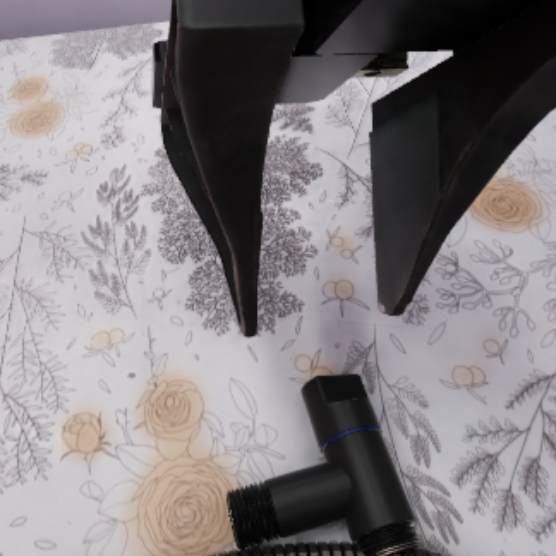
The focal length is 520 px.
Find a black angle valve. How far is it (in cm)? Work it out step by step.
Pixel: (347, 421)
Endpoints: (226, 501), (390, 455)
Apparent span = √((390 - 226)² + (501 - 455)²) = 170 px
Actual span ≈ 6.2 cm
Distance = focal length × actual span / apparent span = 520 × 6.2 / 170 = 19.0 cm
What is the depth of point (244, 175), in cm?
13.0
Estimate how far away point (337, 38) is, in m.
0.128
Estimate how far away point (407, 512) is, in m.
0.179
